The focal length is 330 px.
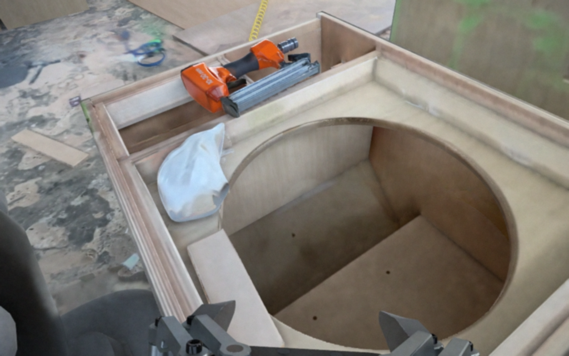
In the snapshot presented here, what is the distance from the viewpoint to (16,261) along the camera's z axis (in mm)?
393

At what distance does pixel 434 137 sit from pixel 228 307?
517 millimetres

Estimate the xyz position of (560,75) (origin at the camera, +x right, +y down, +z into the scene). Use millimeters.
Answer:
(761, -281, 921)

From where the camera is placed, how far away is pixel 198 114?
78.5 cm

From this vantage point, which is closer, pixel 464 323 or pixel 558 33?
pixel 464 323

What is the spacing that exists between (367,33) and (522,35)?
0.551 meters

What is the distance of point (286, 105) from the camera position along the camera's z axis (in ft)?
2.075

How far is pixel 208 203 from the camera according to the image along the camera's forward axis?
48.2 centimetres

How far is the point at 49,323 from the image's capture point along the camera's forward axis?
465mm

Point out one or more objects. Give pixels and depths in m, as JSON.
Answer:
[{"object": "orange nail gun", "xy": [203, 89], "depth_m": 0.589}, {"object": "white plastic bag", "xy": [184, 170], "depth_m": 0.499}, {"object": "loose wooden strip", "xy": [74, 154], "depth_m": 1.723}]

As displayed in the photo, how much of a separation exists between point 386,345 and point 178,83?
0.663 metres

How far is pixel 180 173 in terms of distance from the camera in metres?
0.498

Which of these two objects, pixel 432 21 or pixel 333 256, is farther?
pixel 432 21

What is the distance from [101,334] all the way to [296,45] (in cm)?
76.9

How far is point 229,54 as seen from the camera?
74.0 centimetres

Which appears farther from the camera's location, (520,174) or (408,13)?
(408,13)

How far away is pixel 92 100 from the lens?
25.16 inches

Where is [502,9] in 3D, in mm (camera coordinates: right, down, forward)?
(622, -481, 952)
